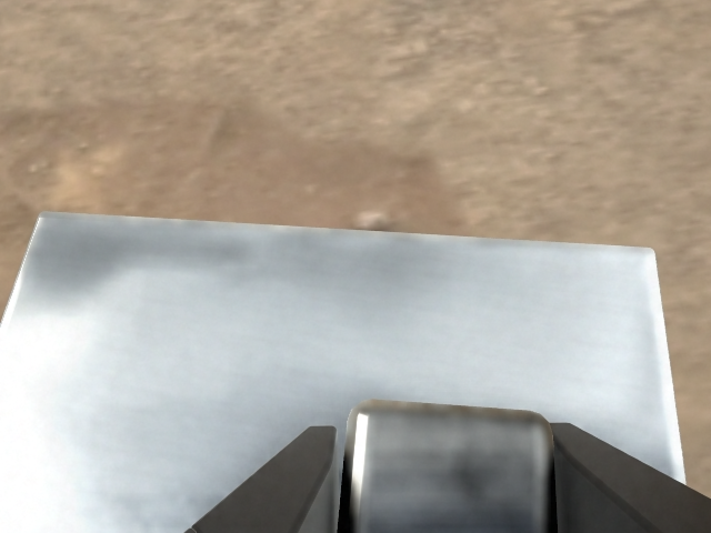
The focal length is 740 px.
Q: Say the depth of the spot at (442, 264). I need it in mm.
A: Close to 152 mm.
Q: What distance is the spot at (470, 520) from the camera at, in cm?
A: That's 8.8 cm.
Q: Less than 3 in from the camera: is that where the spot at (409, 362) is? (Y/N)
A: N
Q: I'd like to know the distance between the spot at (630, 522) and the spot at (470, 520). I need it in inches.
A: Around 0.8 in.
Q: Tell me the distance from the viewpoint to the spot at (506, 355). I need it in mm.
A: Its depth is about 142 mm.
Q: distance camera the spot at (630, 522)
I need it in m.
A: I'd estimate 0.074 m.
